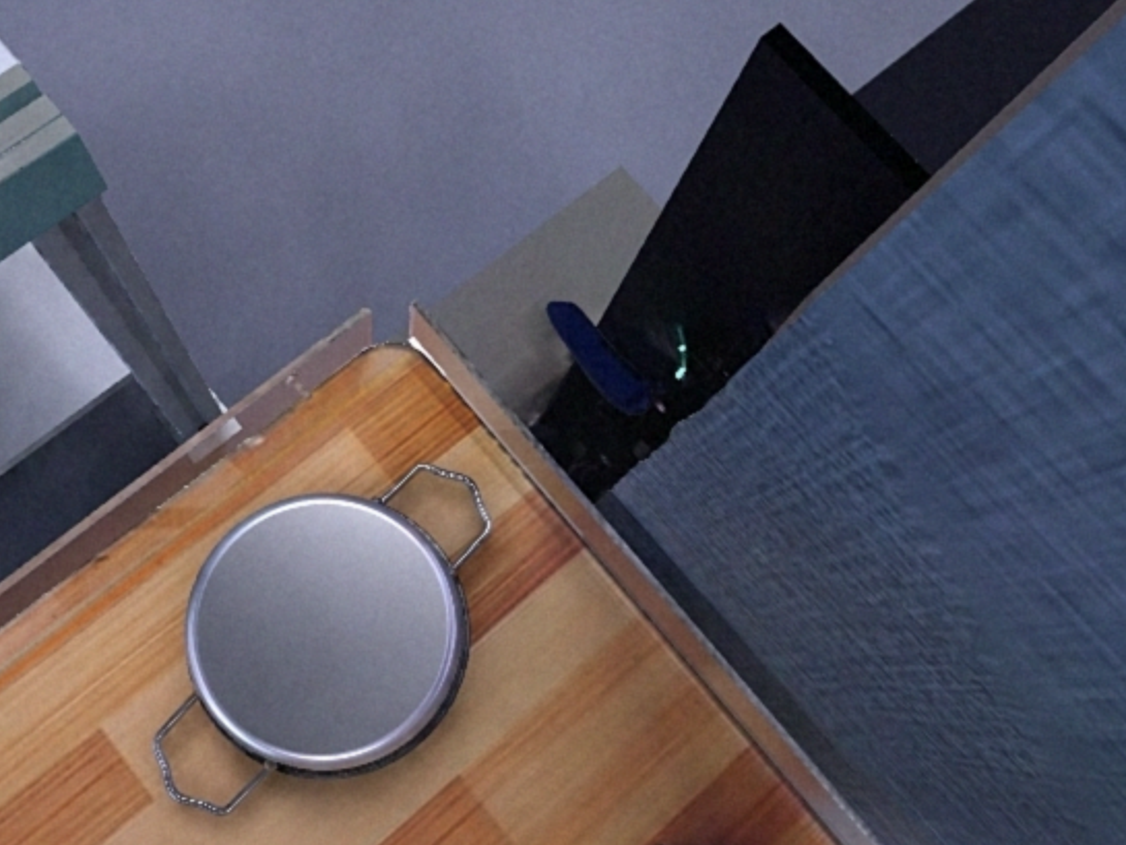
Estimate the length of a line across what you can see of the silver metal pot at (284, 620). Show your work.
Actual size ≈ 9.6 cm
Edges: (281, 500), (363, 774)
Size in the image = √((363 − 281)² + (774 − 500)²) = 286 px
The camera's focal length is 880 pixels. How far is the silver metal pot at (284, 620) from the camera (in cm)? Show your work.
Distance from the camera = focal length × actual size / size in the image = 880 × 9.6 / 286 = 29.5 cm
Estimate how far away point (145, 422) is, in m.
0.853
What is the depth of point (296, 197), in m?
0.909
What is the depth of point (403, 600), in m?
0.281
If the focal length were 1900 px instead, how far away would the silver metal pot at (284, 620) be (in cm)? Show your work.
Distance from the camera = focal length × actual size / size in the image = 1900 × 9.6 / 286 = 63.8 cm
